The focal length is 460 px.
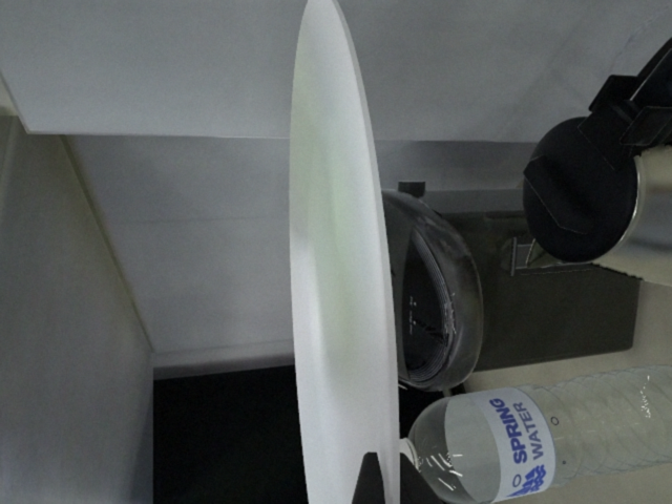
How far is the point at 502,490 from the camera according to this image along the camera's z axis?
1.209ft

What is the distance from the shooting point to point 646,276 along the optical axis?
311 mm

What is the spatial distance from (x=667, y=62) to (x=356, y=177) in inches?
8.15

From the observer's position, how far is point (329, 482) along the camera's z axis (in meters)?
0.251

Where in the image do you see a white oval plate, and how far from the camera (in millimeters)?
(334, 273), 206 millimeters

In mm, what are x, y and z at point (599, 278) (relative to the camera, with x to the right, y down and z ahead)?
(273, 28, 482)

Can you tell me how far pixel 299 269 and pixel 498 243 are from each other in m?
0.208

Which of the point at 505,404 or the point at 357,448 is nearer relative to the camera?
the point at 357,448

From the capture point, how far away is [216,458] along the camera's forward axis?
1.123 m

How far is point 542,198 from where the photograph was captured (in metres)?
0.301

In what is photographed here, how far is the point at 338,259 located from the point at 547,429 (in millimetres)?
292

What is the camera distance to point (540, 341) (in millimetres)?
477

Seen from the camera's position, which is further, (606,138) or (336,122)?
(606,138)

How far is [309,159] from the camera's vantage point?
0.278m

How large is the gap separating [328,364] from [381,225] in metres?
0.156

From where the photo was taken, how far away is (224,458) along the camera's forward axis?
112.7cm

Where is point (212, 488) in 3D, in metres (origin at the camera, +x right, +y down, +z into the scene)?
(-0.289, 0.555, 1.090)

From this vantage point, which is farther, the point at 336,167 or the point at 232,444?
the point at 232,444
